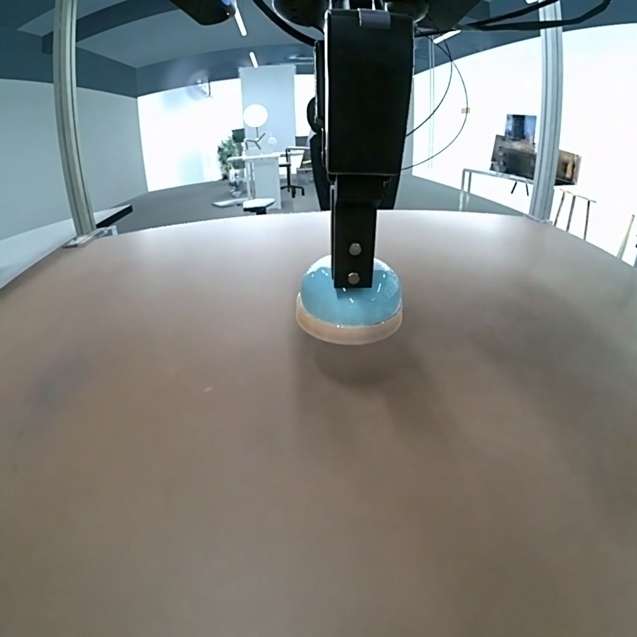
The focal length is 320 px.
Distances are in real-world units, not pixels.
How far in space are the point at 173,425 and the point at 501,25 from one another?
0.37 meters

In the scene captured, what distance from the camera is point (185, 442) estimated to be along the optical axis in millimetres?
170

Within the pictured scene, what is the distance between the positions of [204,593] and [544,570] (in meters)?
0.15

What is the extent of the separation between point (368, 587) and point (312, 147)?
1.60 m

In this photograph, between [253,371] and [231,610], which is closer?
[231,610]

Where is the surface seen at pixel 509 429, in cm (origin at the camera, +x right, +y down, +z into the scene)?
(11.8, 6.8, 16.8)

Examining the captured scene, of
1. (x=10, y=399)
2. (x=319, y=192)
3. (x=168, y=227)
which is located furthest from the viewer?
(x=319, y=192)

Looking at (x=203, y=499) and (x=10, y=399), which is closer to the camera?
(x=203, y=499)

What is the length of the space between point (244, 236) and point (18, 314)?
0.38 meters

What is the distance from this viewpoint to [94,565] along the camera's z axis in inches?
3.83

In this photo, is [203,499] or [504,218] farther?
[504,218]

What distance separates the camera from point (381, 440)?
171 millimetres

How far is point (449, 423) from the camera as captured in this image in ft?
0.58

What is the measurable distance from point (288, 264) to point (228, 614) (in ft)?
1.17

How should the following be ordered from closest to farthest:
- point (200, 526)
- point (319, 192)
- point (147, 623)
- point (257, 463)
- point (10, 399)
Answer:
point (147, 623) → point (200, 526) → point (257, 463) → point (10, 399) → point (319, 192)

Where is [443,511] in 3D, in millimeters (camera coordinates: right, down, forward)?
(61, 94, 130)

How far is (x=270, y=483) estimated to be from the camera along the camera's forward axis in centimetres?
15.0

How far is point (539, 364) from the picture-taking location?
0.707 feet

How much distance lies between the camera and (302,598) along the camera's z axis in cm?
9.8

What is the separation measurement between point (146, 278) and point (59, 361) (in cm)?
17.7

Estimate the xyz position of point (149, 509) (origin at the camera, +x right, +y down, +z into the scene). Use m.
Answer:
(-0.087, 0.098, 0.131)

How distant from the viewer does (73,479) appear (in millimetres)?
137

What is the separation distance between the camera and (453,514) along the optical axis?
0.419ft
